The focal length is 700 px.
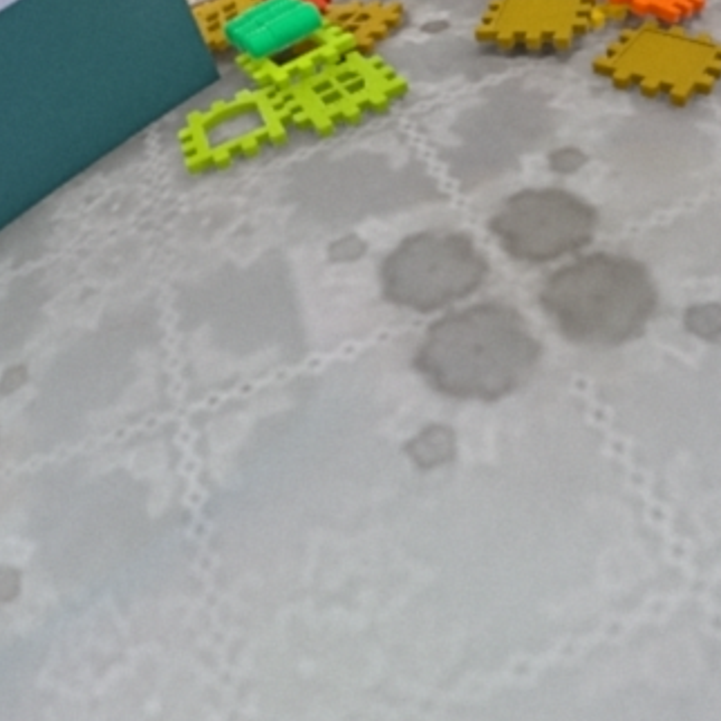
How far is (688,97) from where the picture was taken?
0.822 feet

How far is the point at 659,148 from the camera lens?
0.24 m

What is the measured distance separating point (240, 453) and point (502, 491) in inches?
3.12

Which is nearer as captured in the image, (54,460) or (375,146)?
(54,460)

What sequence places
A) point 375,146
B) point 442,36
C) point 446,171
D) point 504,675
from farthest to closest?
point 442,36, point 375,146, point 446,171, point 504,675

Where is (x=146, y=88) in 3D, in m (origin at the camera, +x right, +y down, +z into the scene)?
(-0.113, -0.141, 0.336)

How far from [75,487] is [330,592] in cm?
9.6

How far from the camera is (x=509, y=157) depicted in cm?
26.1

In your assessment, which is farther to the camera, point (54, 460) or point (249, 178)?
point (249, 178)

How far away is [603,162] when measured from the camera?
0.25 m

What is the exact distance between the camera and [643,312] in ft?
0.67

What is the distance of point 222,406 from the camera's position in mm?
224

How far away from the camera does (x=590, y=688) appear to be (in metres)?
0.15

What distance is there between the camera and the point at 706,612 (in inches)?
5.84

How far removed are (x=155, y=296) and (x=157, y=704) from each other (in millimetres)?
155

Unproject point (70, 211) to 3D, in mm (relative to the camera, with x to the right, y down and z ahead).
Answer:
(-143, -71, 319)

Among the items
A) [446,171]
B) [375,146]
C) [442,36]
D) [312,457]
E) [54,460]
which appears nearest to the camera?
[312,457]

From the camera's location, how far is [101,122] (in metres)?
0.33

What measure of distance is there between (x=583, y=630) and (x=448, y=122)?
212 mm

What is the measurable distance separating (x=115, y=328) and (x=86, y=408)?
0.04 m

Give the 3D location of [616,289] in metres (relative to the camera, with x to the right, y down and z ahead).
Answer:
(0.081, -0.020, 0.211)

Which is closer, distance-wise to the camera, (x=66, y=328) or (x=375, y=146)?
(x=66, y=328)

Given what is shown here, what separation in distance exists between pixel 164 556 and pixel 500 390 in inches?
4.27
